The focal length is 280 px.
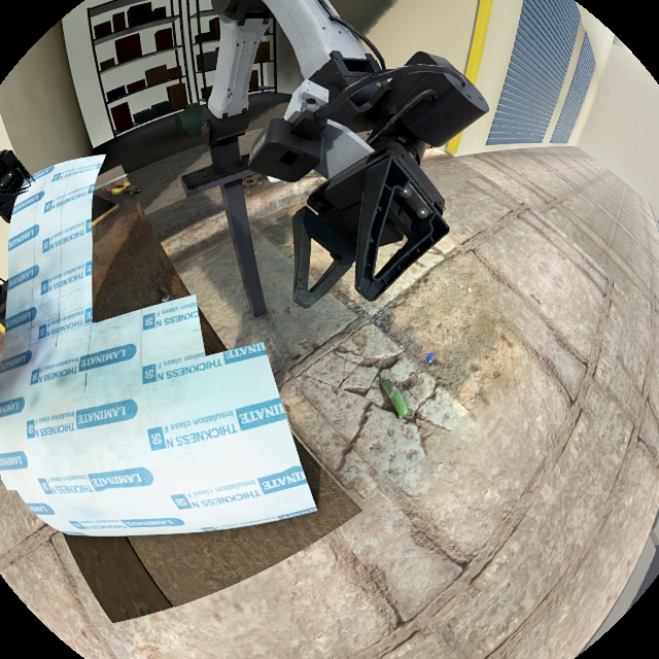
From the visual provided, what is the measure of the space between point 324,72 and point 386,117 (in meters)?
0.076

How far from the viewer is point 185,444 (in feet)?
0.529

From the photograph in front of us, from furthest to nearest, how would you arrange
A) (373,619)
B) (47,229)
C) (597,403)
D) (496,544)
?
(597,403)
(496,544)
(373,619)
(47,229)

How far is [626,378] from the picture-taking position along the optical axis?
2.678 ft

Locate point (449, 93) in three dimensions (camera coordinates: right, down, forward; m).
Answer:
(0.087, -0.171, 0.141)

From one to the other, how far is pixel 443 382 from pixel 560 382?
0.515 metres

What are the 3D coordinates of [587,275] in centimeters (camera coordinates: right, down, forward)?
(153.6, -32.2, 116.7)

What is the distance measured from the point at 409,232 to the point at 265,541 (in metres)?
0.258

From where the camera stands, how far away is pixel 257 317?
0.918 metres

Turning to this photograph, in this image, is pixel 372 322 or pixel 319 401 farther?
pixel 372 322

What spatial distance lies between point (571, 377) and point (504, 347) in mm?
350

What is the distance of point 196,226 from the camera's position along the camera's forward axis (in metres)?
1.040

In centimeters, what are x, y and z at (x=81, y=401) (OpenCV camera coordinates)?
(-19.2, 5.6, 15.5)

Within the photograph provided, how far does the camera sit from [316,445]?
2.312 feet

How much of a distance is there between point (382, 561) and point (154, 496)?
64.9 centimetres

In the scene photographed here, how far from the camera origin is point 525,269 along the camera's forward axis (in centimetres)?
112.0

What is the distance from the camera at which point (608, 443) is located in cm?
66.5

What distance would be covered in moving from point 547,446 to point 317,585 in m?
0.799

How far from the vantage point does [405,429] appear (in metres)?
0.731

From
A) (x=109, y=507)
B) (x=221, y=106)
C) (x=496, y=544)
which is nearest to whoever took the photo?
(x=109, y=507)

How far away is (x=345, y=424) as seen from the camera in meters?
0.740

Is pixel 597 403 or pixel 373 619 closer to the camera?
pixel 373 619

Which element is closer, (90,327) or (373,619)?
(90,327)
